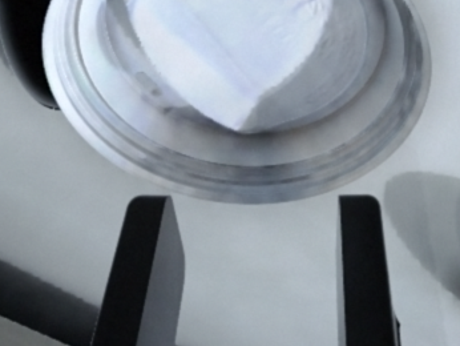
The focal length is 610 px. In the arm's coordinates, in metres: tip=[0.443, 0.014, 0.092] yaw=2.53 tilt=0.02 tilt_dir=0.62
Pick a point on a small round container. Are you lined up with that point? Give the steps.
Small round container: at (295, 103)
Where the gripper would land: (277, 0)
Gap right in the image ≈ 0.004 m
Gap up in the image ≈ -0.036 m
Image right, in the arm's axes = (cos(yaw), sin(yaw)) = (cos(2.53), sin(2.53)) = (-0.819, 0.574)
Image up, in the arm's axes = (-sin(yaw), cos(yaw)) = (-0.574, -0.819)
Move = gap right × image right + gap up × image up = 0.004 × (-0.819, 0.574) + (-0.036) × (-0.574, -0.819) = (0.017, 0.032) m
Target = tip + move = (0.443, 0.014) + (0.017, 0.032) = (0.460, 0.046) m
Distance to move = √(0.017² + 0.032²) = 0.036 m
Lined up (within 0.02 m)? 0.036 ≥ 0.02, so no
